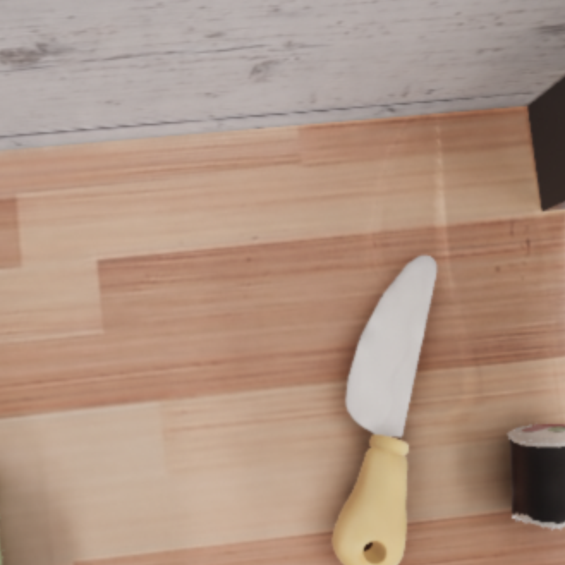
I need to know: is the point at <514, 466> over 110 mm from the camera? Yep.
Give me the range from the camera to the toy knife @ <392, 339>. [mm] 257 mm.
Is the point at <529, 443> more than 400 mm from where the picture was taken? Nope.
For this image, determine the depth of the point at <400, 375>. [mm] 254 mm.
Estimate how far from the lens the point at <363, 354> is. [mm] 254 mm.
What's the spatial distance between the toy knife @ <392, 339> and the point at <363, 354> in mm? 14 mm.
Say the depth of the point at <349, 512>. [mm] 236 mm.
So how far away from us is the point at <560, 433> in this picture in mm? 243 mm.
